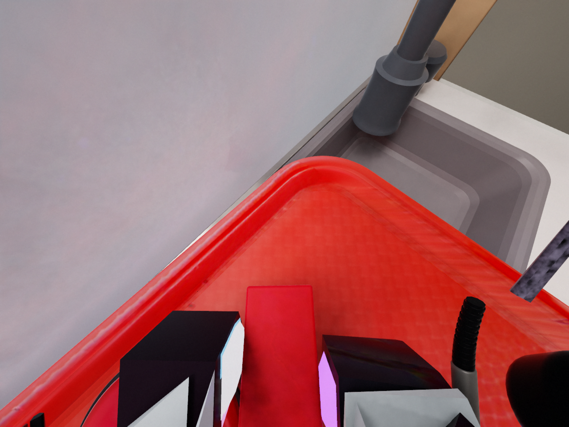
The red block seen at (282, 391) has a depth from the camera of 60 mm.
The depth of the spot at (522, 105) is 1141 mm.
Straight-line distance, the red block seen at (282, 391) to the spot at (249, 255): 88 mm.
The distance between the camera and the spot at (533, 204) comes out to 178 mm.
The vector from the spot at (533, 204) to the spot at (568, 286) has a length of 71 mm.
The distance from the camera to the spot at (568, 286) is 154 mm.
